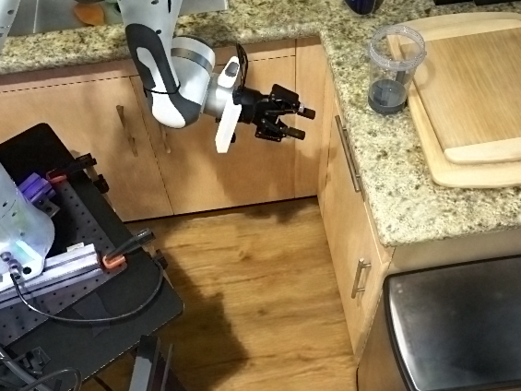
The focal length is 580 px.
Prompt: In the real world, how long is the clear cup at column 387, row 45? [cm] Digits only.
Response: 16.9

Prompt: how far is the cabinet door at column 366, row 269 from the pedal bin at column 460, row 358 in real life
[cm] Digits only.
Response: 29.8

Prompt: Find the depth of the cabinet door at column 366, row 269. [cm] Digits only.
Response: 132.1

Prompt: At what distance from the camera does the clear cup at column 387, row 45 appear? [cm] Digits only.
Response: 111.3

